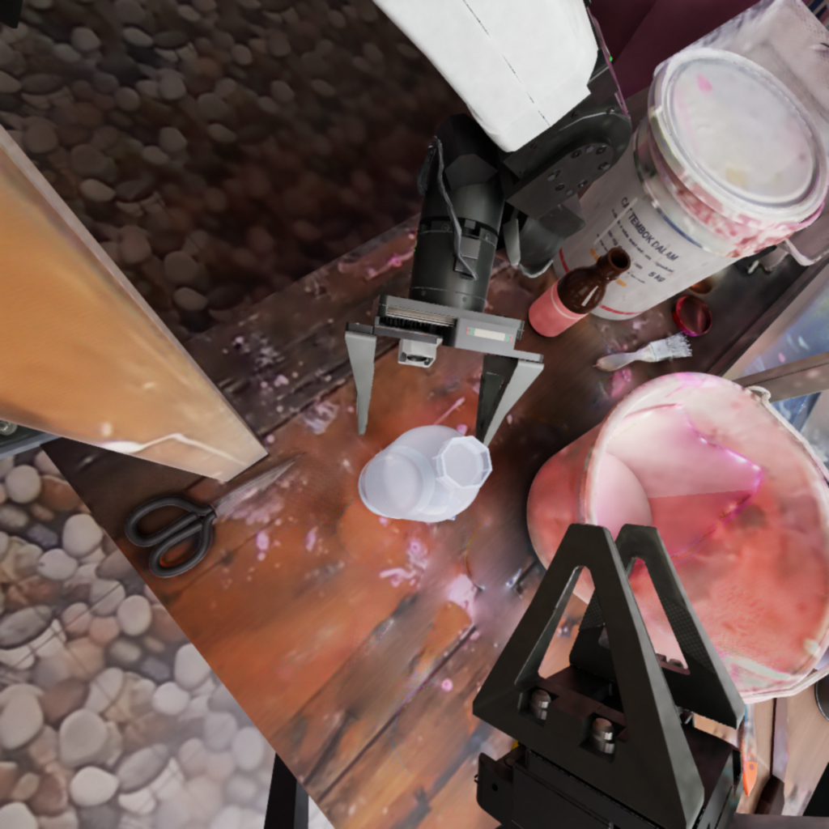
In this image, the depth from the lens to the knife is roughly 16.5 in.
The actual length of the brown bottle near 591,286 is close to 5.1 in.
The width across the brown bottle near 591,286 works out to 1.9 in.
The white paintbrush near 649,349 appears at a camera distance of 20.4 in.
